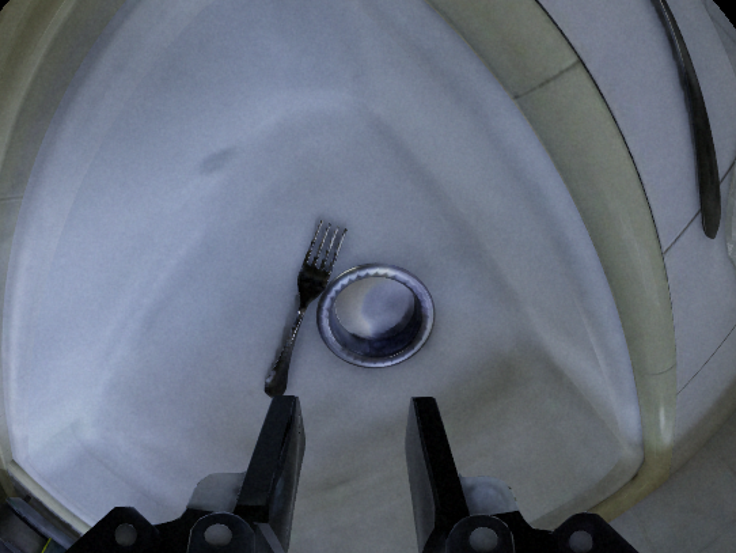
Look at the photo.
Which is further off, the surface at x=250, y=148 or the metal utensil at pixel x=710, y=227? The surface at x=250, y=148.
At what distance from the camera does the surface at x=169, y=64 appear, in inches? 3.9 inches.
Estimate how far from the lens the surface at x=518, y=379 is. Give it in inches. 12.4 inches.
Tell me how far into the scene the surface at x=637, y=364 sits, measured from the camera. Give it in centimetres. 12.1 centimetres.
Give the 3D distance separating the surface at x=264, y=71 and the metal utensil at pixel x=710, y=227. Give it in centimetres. 23.2 centimetres.
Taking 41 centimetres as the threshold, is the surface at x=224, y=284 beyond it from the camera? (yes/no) No.
